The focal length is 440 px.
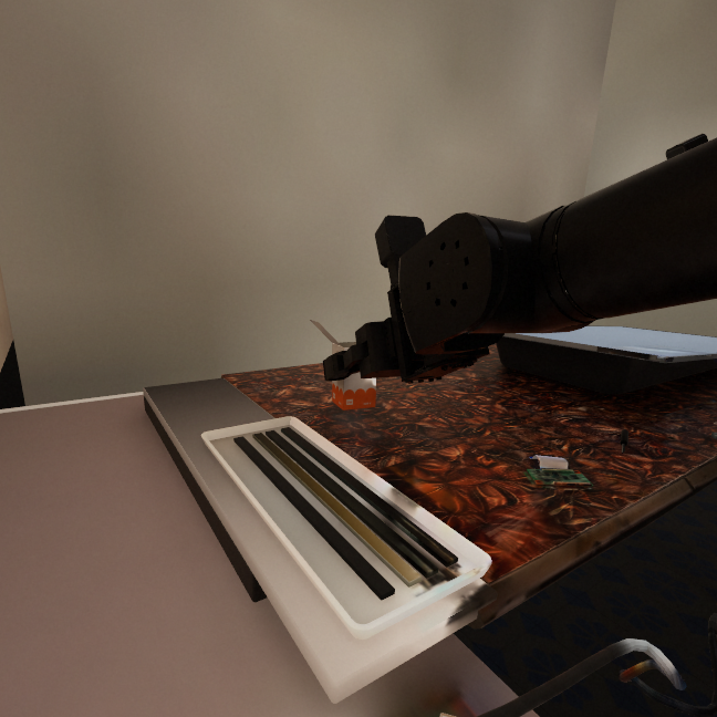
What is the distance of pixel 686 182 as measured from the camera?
0.203m

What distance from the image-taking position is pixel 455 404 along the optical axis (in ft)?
2.304

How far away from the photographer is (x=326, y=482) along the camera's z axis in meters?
0.429

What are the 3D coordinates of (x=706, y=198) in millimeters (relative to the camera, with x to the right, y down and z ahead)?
(150, -68, 195)

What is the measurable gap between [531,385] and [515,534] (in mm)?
504

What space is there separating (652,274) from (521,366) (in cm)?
72.5

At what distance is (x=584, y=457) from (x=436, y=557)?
290mm

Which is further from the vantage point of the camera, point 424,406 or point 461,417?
point 424,406

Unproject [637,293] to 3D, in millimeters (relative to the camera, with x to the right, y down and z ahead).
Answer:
(147, -34, 235)

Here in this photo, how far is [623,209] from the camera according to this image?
227 millimetres

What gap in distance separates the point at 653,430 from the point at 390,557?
492 mm

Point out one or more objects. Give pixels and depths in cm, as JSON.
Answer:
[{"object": "flat rectangular panel", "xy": [525, 354], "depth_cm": 89.7}, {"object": "green circuit board", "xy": [560, 479], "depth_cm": 46.1}, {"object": "black strip", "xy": [342, 496], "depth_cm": 40.6}]

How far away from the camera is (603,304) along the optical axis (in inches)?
10.01

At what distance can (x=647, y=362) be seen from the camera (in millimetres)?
787

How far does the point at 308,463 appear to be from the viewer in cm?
46.9

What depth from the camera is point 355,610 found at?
0.279m

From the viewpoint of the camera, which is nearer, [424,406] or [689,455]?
[689,455]

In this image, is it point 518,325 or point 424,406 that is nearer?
point 518,325
